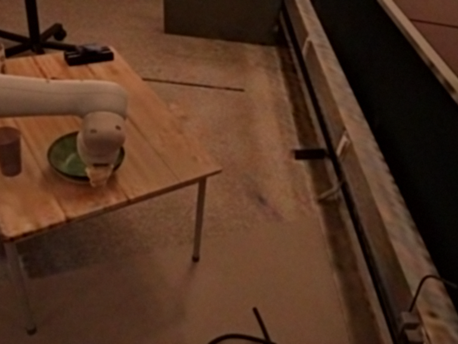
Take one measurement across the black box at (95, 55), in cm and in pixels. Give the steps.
True size ~ 17.4 cm
Opposite edges: (64, 59), (113, 53)
Apparent size = sqrt((113 - 64)**2 + (59 - 53)**2) = 49 px
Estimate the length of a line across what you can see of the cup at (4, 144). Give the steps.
True size ~ 12.7 cm
Opposite edges: (4, 126), (6, 176)
Apparent size = sqrt((6 - 4)**2 + (176 - 126)**2) = 50 px
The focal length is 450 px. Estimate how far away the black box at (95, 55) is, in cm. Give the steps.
Distance = focal length * true size / apparent size = 450 * 17.4 / 49 = 159.8 cm
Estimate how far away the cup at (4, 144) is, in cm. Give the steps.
Distance = focal length * true size / apparent size = 450 * 12.7 / 50 = 114.3 cm
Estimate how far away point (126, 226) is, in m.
1.672
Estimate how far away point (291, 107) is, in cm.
252.0
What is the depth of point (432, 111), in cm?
136.2
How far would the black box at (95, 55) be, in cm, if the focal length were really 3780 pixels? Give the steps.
Distance = focal length * true size / apparent size = 3780 * 17.4 / 49 = 1342.3 cm
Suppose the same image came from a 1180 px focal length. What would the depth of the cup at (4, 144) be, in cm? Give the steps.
Distance = focal length * true size / apparent size = 1180 * 12.7 / 50 = 299.7 cm
